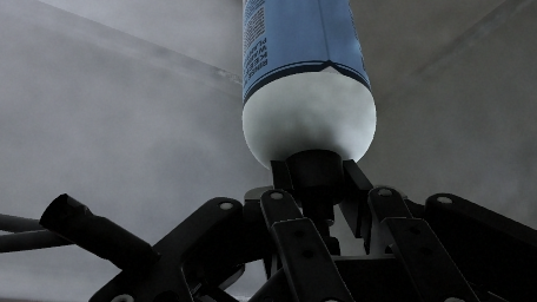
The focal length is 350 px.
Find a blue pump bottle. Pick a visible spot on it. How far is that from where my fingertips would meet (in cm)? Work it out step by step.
Where the fingertips would meet: pixel (310, 176), depth ≈ 17.4 cm
Blue pump bottle: pixel (292, 110), depth ≈ 14.8 cm
Ahead = object depth - fingertip depth = 14.8 - 17.4 = -2.6 cm
Right of the fingertips ≈ -1.1 cm
Down from the fingertips ≈ -3.1 cm
Total distance = √(ahead² + right² + down²) = √((-2.6)² + (-1.1)² + (-3.1)²) = 4.2 cm
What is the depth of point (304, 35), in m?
0.165
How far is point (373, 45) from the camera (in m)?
0.296
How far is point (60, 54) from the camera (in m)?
0.254
